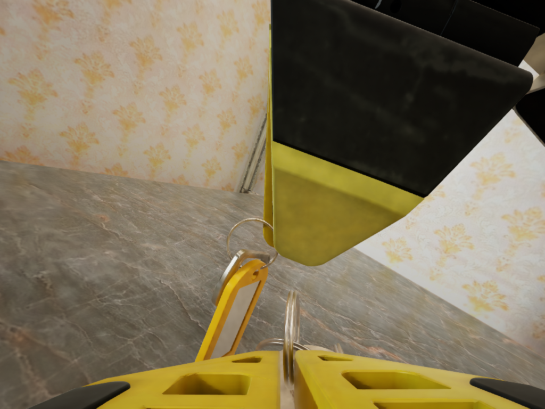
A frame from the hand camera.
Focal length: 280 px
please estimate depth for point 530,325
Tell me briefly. In camera coordinates, point 530,325 has a depth of 15.7 inches.
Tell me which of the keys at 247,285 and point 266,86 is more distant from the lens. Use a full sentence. In this photo, of the keys at 247,285 and point 266,86, the more distant one is point 266,86.
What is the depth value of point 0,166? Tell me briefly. Point 0,166 has a depth from the camera of 13.7 inches.
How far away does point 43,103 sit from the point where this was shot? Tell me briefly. In camera coordinates, point 43,103 has a depth of 17.8 inches.
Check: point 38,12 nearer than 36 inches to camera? Yes
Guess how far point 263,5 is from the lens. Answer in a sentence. The distance between the camera and point 263,5 comes out to 25.0 inches.
